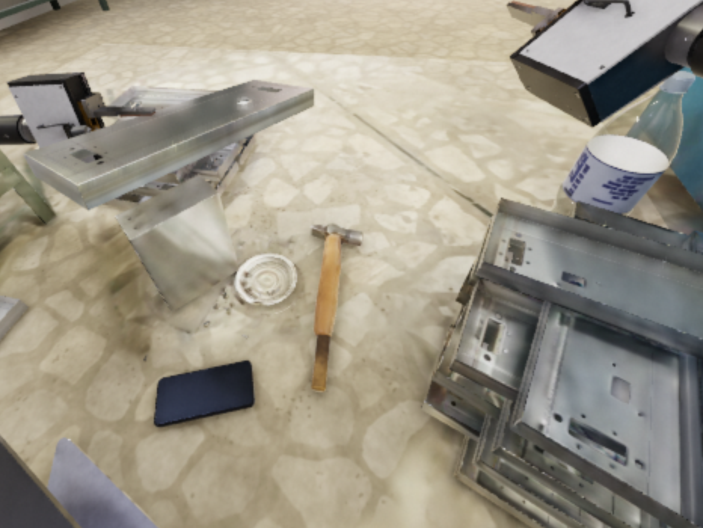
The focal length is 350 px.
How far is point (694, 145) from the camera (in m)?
0.681
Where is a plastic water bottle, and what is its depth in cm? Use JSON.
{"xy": [656, 121], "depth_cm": 48.6}
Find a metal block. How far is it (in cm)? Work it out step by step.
Pixel: (190, 249)
Opposite edges: (143, 264), (224, 216)
Apparent size = √((224 − 143)² + (264 − 216)²) = 94 px
True size ≈ 15.3 cm
Depth = focal length × true size / apparent size = 350 × 15.3 / 94 = 57.0 cm
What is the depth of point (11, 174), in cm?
76.3
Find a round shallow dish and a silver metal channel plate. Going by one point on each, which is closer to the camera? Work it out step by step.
Round shallow dish: at (266, 276), depth ≈ 71.5 cm
Silver metal channel plate: at (205, 124), depth ≈ 44.2 cm
Comparison: 44.2 < 71.5
Closer to the camera: silver metal channel plate
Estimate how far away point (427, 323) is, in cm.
62.7
